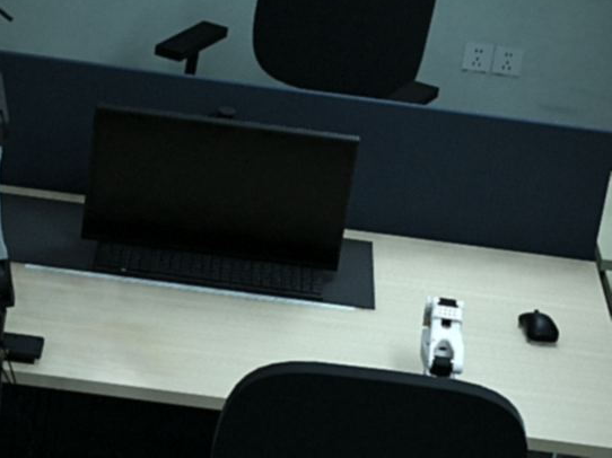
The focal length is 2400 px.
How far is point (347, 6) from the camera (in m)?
6.00
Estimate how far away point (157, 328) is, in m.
4.30
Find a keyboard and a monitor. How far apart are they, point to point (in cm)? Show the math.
Keyboard: pixel (212, 273), depth ≈ 450.7 cm
Monitor: pixel (134, 166), depth ≈ 449.0 cm
Offset in the image plane ≈ 24.9 cm
Depth offset = 450.7 - 449.0 = 1.7 cm
Total distance = √(offset in the image plane² + depth offset²) = √(24.9² + 1.7²) = 25.0 cm
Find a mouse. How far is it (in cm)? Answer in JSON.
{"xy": [549, 331], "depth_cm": 444.7}
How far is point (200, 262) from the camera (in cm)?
455.8
